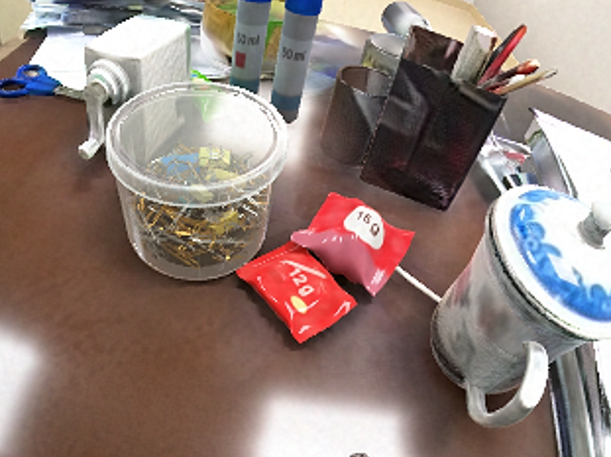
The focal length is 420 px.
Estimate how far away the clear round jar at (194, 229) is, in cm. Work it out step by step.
True size ≈ 8.1 cm
Edge pixels: (126, 229), (267, 229)
Apparent size = 267 − 126 = 141 px
Distance = focal length × true size ÷ apparent size = 420 × 8.1 ÷ 141 = 24.1 cm
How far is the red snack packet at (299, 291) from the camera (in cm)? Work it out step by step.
True size ≈ 5.7 cm
Edge pixels: (266, 255), (330, 325)
Apparent size = √((330 − 266)² + (325 − 255)²) = 95 px
Distance = focal length × true size ÷ apparent size = 420 × 5.7 ÷ 95 = 25.2 cm
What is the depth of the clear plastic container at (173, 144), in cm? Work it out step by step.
True size ≈ 9.3 cm
Edge pixels: (106, 144), (288, 144)
Apparent size = 288 − 106 = 182 px
Distance = focal length × true size ÷ apparent size = 420 × 9.3 ÷ 182 = 21.5 cm
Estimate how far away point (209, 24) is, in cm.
38.5
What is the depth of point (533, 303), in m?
0.14
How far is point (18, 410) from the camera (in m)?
0.17
